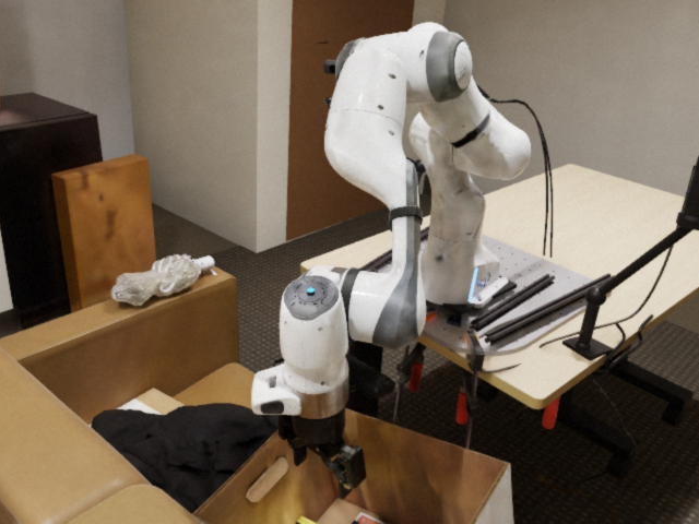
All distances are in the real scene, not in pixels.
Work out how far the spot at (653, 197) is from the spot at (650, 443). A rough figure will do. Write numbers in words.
Eighty-three centimetres
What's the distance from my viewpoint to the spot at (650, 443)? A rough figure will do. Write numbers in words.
Two hundred twenty-nine centimetres
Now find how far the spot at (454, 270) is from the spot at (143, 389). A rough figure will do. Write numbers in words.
Seventy-eight centimetres
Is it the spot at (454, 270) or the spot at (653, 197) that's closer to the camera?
The spot at (454, 270)
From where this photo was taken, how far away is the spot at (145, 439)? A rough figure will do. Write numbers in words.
One hundred thirty-four centimetres
